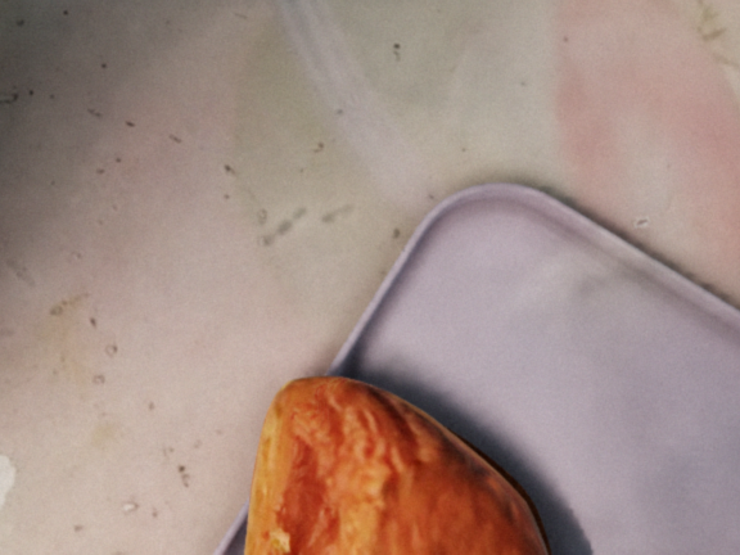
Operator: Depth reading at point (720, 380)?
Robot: 34.1 centimeters
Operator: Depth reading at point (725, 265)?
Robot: 35.6 centimeters
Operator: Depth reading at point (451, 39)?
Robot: 36.6 centimeters
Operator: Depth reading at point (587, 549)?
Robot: 32.1 centimeters
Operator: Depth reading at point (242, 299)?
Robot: 33.2 centimeters
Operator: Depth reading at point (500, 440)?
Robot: 32.7 centimeters
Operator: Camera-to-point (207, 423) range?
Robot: 32.0 centimeters
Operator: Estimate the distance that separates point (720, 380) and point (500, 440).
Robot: 8.3 centimeters
